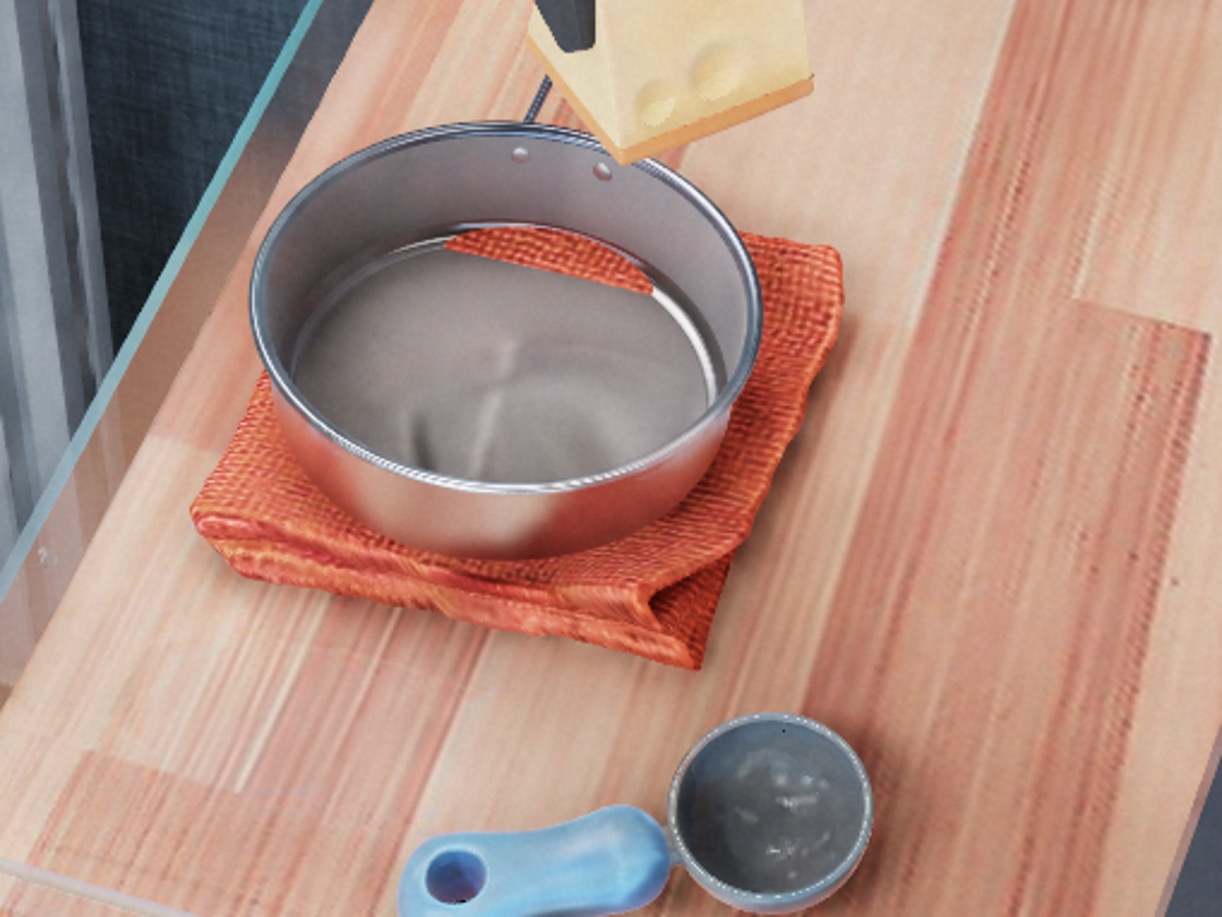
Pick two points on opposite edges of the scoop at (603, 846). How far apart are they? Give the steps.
Real size ≈ 8.5 cm
Opposite edges: (398, 887), (871, 793)
Size in the image = sqrt((871 - 398)^2 + (887 - 793)^2) = 482 px
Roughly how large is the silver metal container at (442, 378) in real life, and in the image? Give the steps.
Real size ≈ 9.9 cm
Opposite edges: (281, 427), (744, 243)
Size in the image = sqrt((744 - 281)^2 + (427 - 243)^2) = 498 px
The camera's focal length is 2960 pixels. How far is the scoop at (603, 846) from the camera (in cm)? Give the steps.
Depth = focal length * real size / size in the image = 2960 * 8.5 / 482 = 52.2 cm
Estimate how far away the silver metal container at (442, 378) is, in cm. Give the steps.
Depth = focal length * real size / size in the image = 2960 * 9.9 / 498 = 58.8 cm
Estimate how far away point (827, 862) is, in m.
0.526
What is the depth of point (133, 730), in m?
0.542
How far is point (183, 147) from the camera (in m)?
1.097
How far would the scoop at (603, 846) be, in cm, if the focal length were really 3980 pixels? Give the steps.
Depth = focal length * real size / size in the image = 3980 * 8.5 / 482 = 70.2 cm
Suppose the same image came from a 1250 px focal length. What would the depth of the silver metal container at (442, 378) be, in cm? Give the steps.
Depth = focal length * real size / size in the image = 1250 * 9.9 / 498 = 24.8 cm
